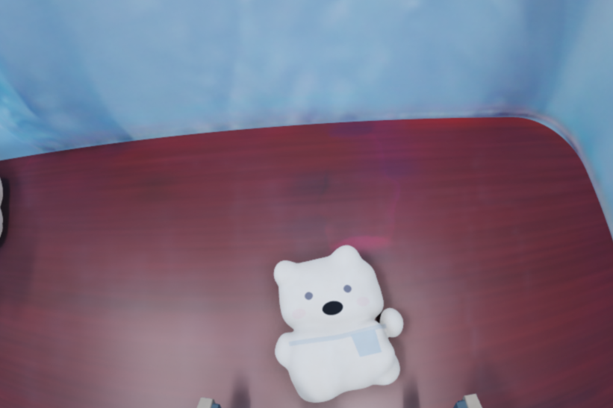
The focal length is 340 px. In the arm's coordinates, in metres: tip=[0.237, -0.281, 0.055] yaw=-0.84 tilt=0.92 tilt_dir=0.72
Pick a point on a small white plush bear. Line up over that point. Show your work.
Small white plush bear: at (327, 342)
Going straight down, the gripper lands at: (336, 388)
Error right in the image ≈ -0.004 m
Error up in the image ≈ 0.021 m
Image right, in the arm's axes = (cos(yaw), sin(yaw)) = (cos(-0.84), sin(-0.84)) = (0.667, -0.745)
Image up, in the arm's axes = (-sin(yaw), cos(yaw)) = (0.745, 0.667)
Move = error right × image right + error up × image up = -0.004 × (0.667, -0.745) + 0.021 × (0.745, 0.667) = (0.013, 0.017) m
Goal = tip + move = (0.237, -0.281) + (0.013, 0.017) = (0.250, -0.264) m
Length of the move = √(0.013² + 0.017²) = 0.021 m
Lined up to begin with (within 0.02 m)? 0.021 ≥ 0.02, so no
